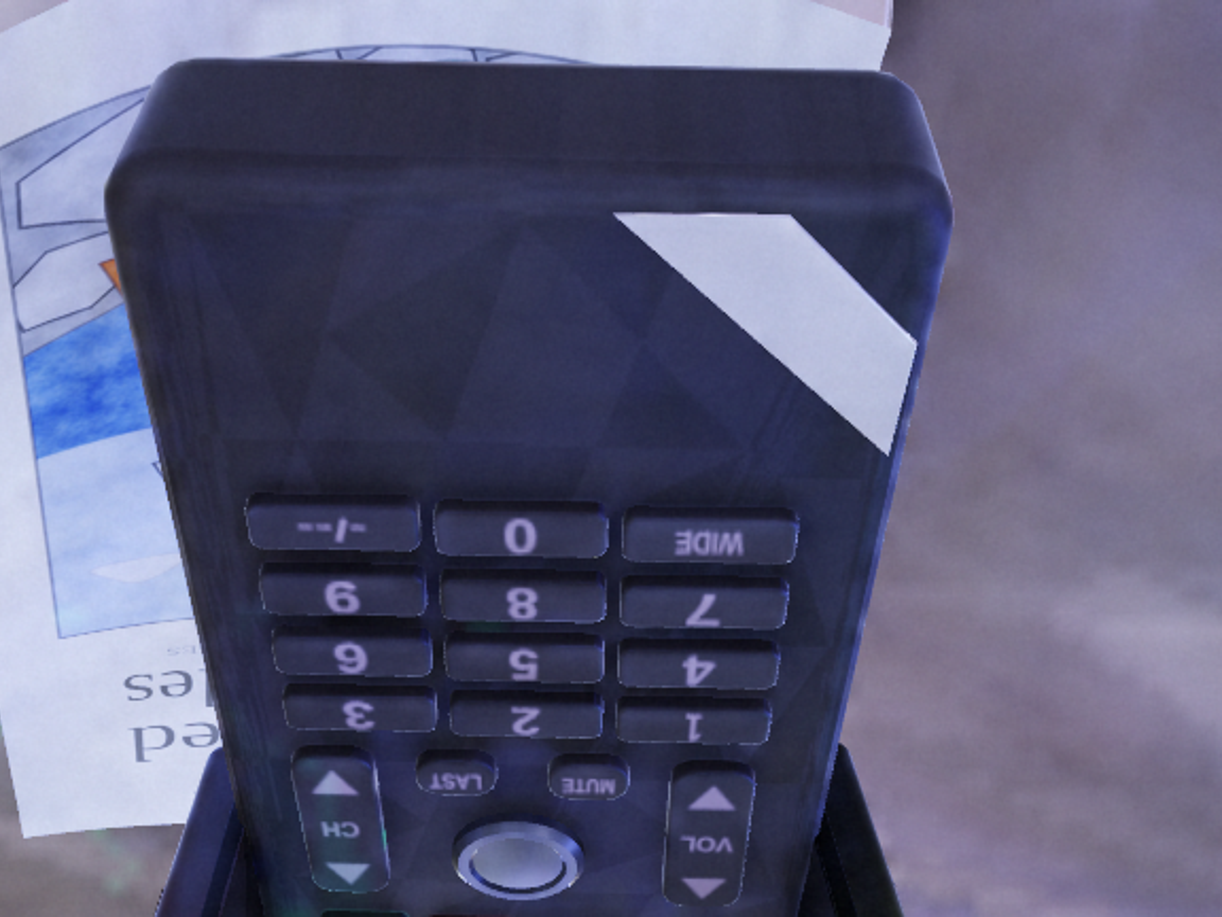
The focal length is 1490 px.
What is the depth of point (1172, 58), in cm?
20.3
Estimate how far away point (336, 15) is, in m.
0.18
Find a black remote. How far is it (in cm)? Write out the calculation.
Location: (633, 648)
Edge pixels: (165, 487), (894, 487)
Size in pixels = 894 - 165 = 729 px
Actual size ~ 5.4 cm
Depth = focal length * actual size / size in pixels = 1490 * 5.4 / 729 = 11.0 cm
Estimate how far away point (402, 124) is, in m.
0.10
